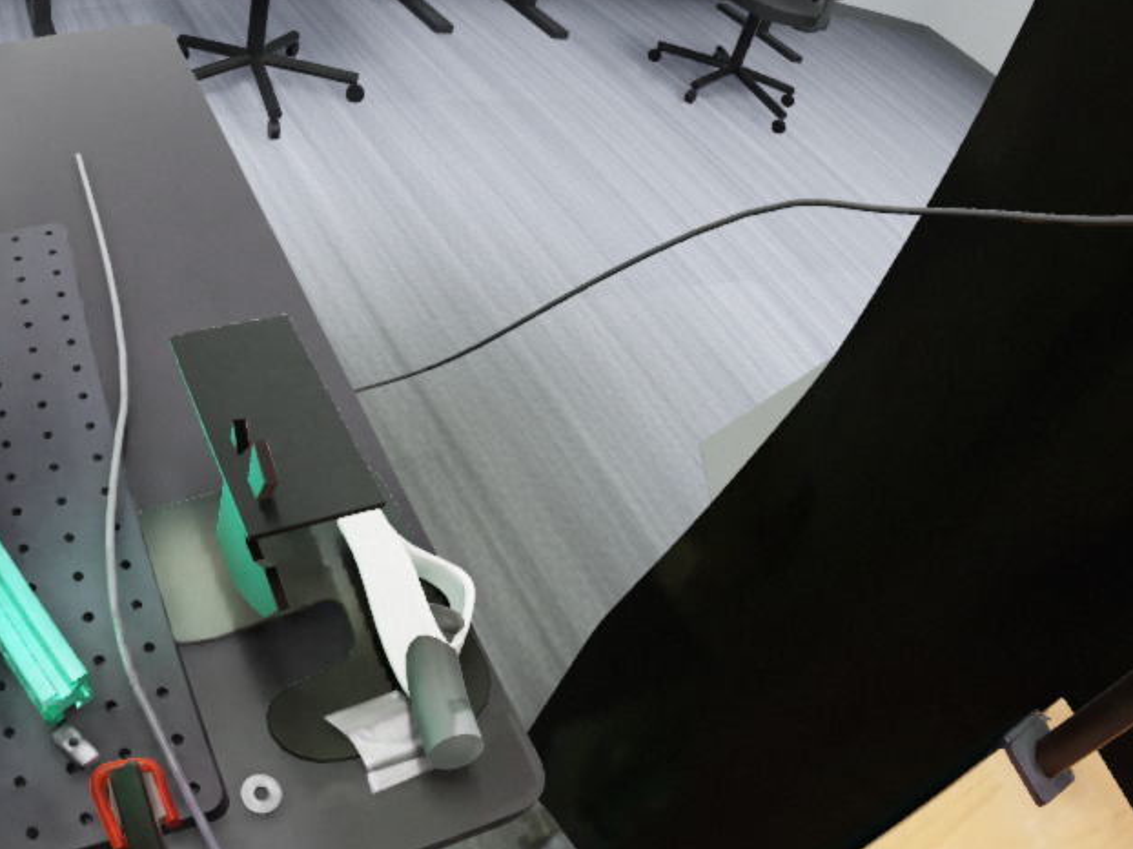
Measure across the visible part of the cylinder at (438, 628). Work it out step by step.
Real size ≈ 4.6 cm
Edge pixels: (384, 648), (471, 616)
Size in pixels = √((471 − 384)² + (648 − 616)²) = 93 px
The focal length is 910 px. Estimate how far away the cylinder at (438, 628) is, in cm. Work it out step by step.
Distance from the camera = focal length × real size / size in pixels = 910 × 4.6 / 93 = 45.0 cm
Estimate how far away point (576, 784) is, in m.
1.229
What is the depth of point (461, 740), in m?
0.391
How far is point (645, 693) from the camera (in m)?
1.019
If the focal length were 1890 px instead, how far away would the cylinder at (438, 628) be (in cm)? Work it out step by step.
Distance from the camera = focal length × real size / size in pixels = 1890 × 4.6 / 93 = 93.5 cm
